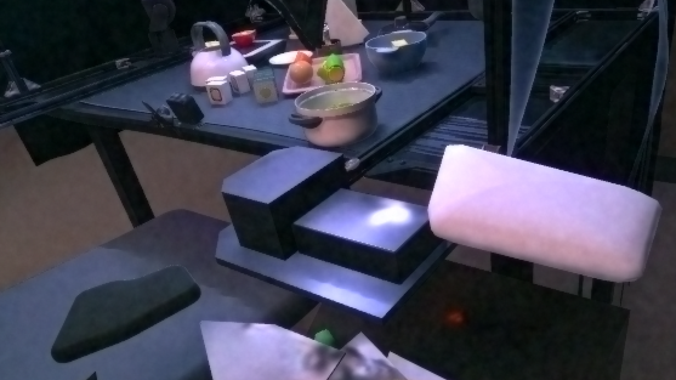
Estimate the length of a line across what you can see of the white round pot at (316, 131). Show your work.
True size ≈ 12.4 cm
Edges: (288, 114), (377, 114)
Apparent size = 377 − 288 = 89 px
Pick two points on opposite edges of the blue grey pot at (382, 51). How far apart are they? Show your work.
True size ≈ 10.9 cm
Edges: (369, 59), (425, 45)
Apparent size = √((425 − 369)² + (59 − 45)²) = 58 px
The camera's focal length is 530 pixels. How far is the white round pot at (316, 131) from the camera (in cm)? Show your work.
Depth = focal length × true size / apparent size = 530 × 12.4 / 89 = 73.8 cm
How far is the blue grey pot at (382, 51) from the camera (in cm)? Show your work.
Depth = focal length × true size / apparent size = 530 × 10.9 / 58 = 99.6 cm
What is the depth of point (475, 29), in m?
1.215
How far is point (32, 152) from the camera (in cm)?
130.5
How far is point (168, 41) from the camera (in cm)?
132.4
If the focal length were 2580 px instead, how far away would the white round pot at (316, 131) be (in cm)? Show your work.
Depth = focal length × true size / apparent size = 2580 × 12.4 / 89 = 359.5 cm
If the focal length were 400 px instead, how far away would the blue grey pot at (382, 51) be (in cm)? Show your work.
Depth = focal length × true size / apparent size = 400 × 10.9 / 58 = 75.2 cm
